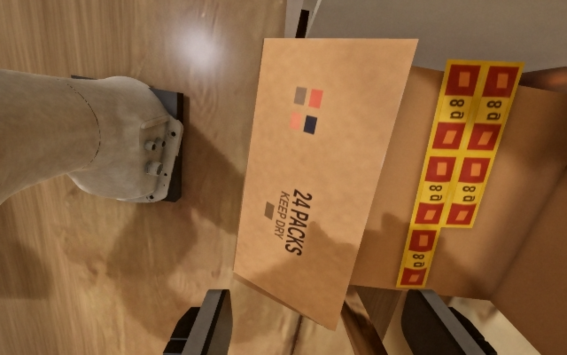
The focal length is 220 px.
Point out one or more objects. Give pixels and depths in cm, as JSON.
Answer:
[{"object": "brown printed cardboard box", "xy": [330, 224], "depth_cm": 20.2}]

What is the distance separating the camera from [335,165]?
7.41 inches

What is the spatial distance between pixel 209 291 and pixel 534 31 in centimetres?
35.1

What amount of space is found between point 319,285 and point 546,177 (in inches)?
11.94

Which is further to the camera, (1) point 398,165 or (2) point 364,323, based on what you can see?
(2) point 364,323

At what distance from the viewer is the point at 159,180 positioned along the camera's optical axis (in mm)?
414

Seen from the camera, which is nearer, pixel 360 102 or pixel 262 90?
pixel 360 102

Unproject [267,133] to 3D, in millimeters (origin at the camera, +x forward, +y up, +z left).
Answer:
(229, 45, 16)

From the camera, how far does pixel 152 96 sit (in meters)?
0.366

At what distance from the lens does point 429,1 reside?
7.60 inches

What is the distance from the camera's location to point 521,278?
286 mm

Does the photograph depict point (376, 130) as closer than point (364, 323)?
Yes

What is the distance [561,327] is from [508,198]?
142 mm

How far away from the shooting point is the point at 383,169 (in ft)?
0.849

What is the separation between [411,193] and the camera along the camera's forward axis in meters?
0.269

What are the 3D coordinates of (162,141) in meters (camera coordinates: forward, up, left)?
(0.365, 0.059, 0.200)

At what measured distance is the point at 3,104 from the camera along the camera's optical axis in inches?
6.73

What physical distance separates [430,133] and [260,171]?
19.4 cm
